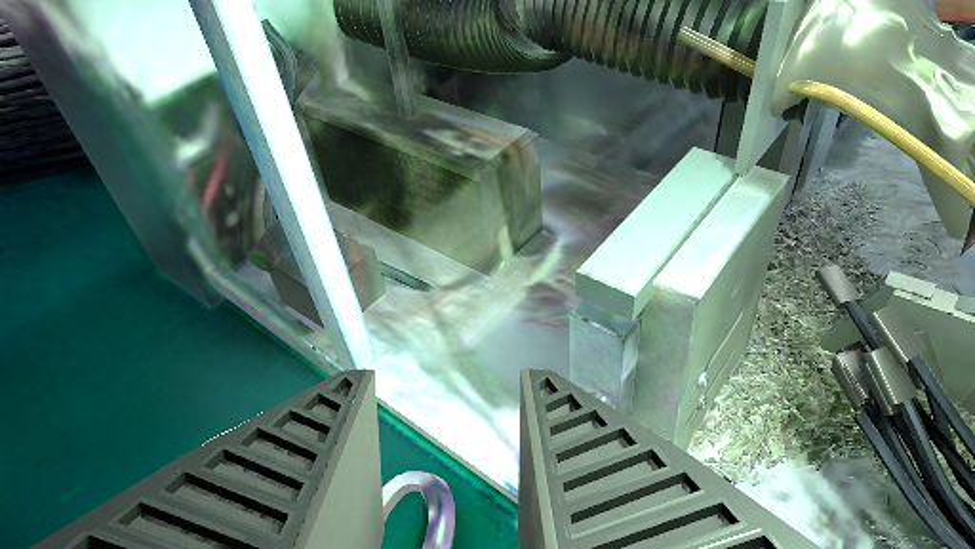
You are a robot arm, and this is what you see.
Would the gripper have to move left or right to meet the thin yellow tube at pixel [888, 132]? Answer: right
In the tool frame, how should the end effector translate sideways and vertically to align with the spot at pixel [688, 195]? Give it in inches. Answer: right 2.5 and up 0.7
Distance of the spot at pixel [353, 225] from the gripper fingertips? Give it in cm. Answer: 25.4
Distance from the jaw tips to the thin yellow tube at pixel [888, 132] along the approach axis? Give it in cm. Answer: 8.4
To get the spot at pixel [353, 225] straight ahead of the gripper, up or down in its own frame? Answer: down
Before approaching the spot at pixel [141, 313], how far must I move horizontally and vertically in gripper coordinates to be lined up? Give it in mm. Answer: left 167 and down 64
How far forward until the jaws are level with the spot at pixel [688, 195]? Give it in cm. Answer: 10.2
